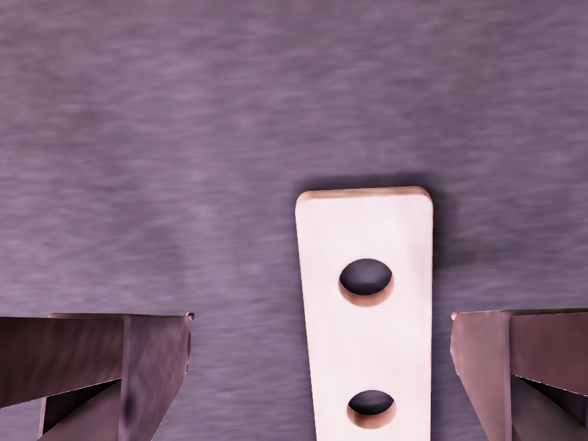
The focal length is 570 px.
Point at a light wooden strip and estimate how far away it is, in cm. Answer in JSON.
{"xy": [345, 360], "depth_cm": 13.5}
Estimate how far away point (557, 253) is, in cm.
13.2
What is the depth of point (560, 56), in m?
0.114
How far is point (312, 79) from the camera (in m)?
0.115
